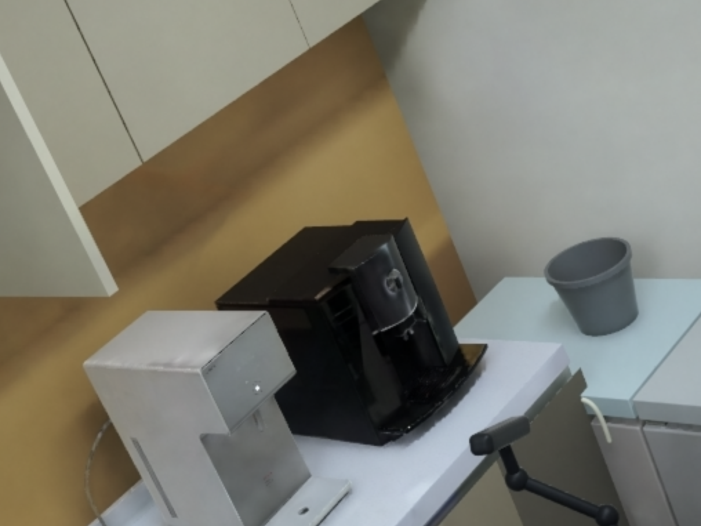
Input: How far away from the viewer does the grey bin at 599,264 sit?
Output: 2.99 m
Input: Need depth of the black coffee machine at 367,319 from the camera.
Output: 2.52 m
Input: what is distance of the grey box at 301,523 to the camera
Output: 2.41 m
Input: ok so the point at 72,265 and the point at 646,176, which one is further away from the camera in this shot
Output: The point at 646,176
